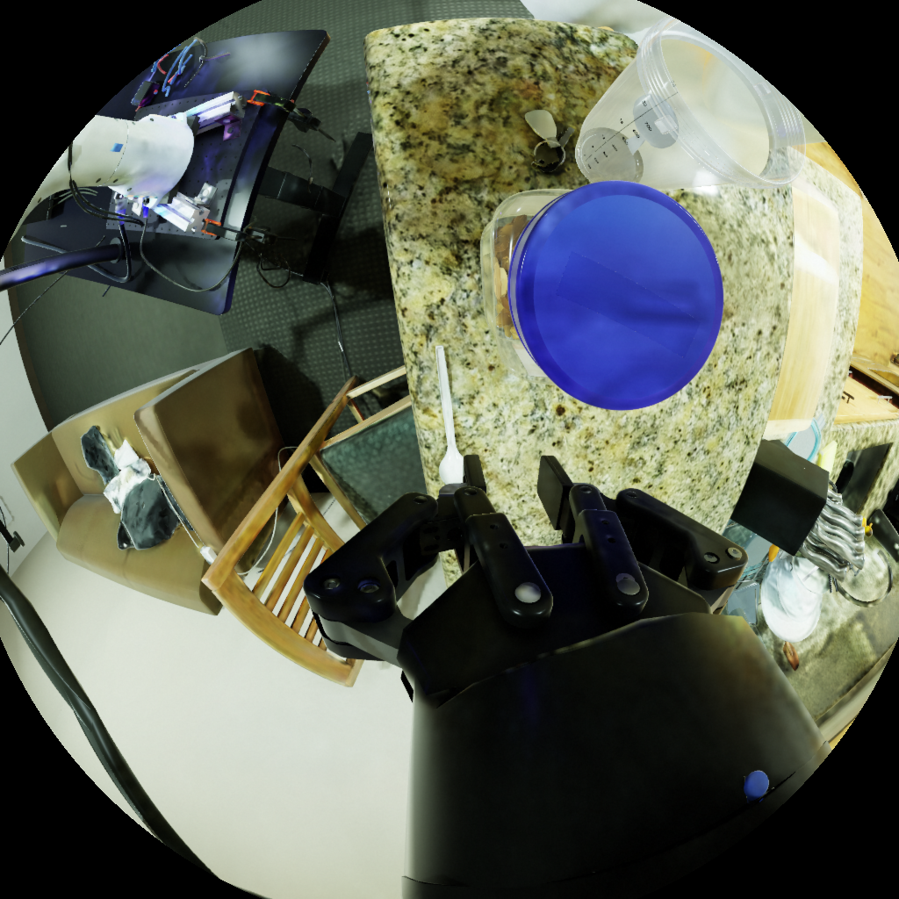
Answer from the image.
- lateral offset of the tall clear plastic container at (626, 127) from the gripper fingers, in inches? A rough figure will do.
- 3 inches right
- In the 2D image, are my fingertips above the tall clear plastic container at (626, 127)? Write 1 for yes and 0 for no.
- 0
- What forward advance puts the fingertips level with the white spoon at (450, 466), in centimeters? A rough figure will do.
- about 19 centimeters
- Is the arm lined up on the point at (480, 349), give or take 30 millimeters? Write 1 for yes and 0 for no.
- 0
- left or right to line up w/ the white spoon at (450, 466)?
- left
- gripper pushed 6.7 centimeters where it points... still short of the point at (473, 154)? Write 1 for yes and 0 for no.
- 1
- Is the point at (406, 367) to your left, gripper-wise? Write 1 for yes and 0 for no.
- 1
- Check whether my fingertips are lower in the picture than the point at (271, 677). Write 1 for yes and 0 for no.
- 0
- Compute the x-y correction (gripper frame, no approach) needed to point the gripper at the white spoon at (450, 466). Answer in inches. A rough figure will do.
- 1 inch left, 3 inches down
